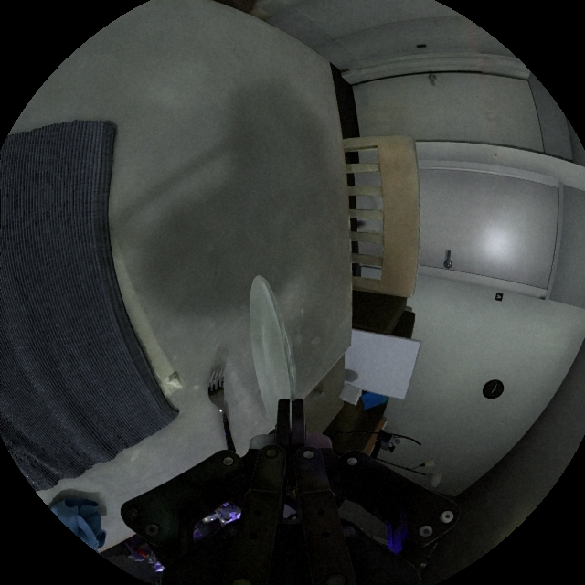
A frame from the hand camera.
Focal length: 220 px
Find the distance between the point at 174,183 and the camera. In centimetres, please. Digits only.
Answer: 18.0
How far does the camera sit from the point at 175,443 in centimetres? Digits only.
Answer: 21.8
distance from camera to the fork at 216,393 in centimetres? Digits only.
Answer: 26.3
camera to the wooden chair at 401,198 distance pls
In centimetres, please. Digits only.
Answer: 48.4
